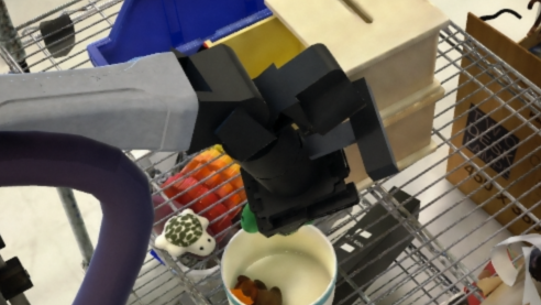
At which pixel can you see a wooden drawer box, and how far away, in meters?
[406, 128], 1.072 meters

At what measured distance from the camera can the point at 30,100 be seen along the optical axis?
0.628 metres

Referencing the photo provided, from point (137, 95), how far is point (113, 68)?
3.3 centimetres

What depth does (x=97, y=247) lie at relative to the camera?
35.6 cm

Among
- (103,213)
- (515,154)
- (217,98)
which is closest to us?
(103,213)

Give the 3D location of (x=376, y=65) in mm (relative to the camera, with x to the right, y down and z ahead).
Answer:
(114, -93, 959)

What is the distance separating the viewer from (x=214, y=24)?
1250 millimetres

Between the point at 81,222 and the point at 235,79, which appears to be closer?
the point at 235,79

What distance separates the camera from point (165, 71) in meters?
0.683

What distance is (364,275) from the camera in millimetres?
1630

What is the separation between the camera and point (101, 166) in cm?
32.5

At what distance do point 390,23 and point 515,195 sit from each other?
0.958 metres

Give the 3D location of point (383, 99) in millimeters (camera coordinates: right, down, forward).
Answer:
(127, -60, 1010)

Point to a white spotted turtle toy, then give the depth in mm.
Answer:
(194,232), 1044 mm

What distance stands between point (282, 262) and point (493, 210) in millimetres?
994

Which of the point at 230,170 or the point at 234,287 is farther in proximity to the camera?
the point at 230,170

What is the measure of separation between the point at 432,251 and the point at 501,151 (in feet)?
2.520

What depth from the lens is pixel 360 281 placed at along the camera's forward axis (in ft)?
5.342

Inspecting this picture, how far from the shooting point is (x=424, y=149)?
112.5 cm
